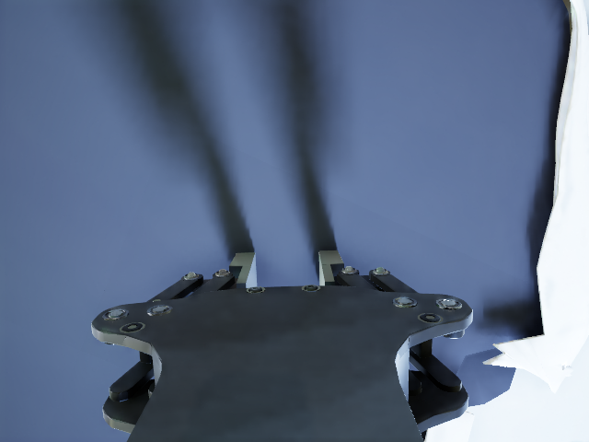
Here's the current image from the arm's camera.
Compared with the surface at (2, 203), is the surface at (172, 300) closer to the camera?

yes

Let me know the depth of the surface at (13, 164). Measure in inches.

Looks like 6.7 inches.

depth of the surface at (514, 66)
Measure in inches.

Estimated at 6.4 inches.

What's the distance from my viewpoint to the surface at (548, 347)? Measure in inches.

That's 7.0 inches.

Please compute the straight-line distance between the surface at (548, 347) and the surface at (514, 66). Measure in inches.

The distance is about 4.3 inches.

